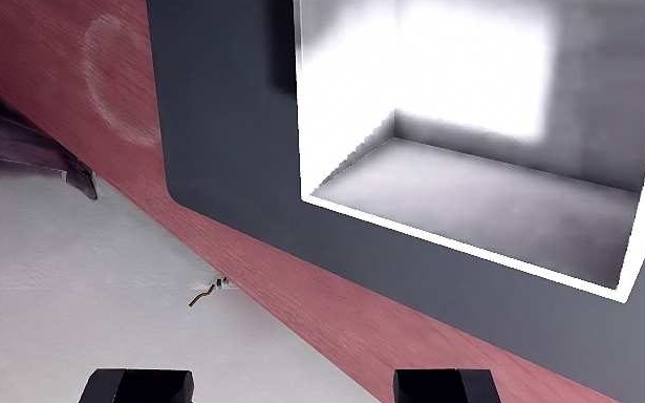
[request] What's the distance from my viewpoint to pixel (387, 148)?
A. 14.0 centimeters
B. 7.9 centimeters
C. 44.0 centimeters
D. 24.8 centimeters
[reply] D
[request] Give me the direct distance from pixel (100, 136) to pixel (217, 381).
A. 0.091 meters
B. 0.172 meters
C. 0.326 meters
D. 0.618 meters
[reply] B
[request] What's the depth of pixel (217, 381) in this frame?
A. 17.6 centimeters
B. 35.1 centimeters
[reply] B
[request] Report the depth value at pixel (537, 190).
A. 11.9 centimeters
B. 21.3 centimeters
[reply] B
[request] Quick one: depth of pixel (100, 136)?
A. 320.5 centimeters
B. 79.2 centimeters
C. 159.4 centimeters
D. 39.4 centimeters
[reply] D
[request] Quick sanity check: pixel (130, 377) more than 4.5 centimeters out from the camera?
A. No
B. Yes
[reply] B
